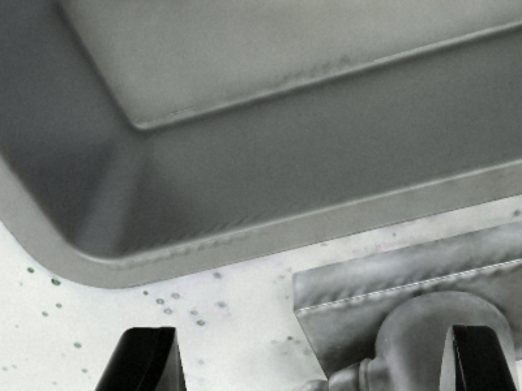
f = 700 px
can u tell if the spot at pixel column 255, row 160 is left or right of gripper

Left.

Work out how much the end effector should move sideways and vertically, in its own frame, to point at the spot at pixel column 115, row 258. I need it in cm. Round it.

7 cm left, 5 cm down.

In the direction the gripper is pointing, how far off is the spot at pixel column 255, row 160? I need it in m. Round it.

About 0.15 m.

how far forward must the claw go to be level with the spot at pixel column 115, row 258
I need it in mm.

About 126 mm.

